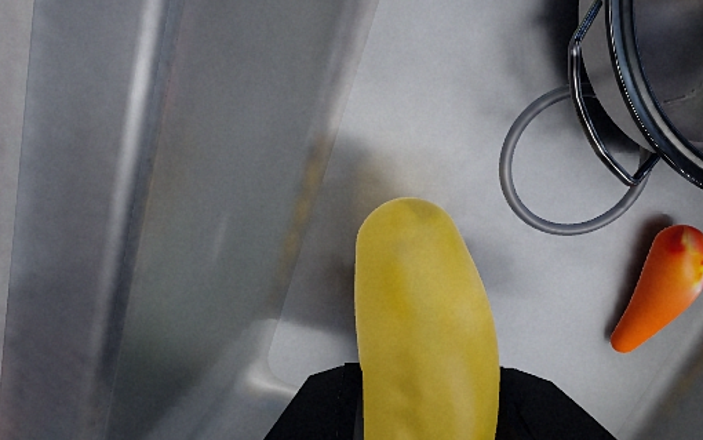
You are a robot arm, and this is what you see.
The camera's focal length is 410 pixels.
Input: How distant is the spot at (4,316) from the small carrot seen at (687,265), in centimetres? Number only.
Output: 14.9
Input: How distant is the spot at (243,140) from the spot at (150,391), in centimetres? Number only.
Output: 5.2
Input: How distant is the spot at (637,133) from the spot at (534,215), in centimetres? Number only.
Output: 3.4
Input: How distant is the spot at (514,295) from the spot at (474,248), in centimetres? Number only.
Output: 2.1
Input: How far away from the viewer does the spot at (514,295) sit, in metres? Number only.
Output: 0.127
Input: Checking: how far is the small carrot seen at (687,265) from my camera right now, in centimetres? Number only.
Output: 10.3
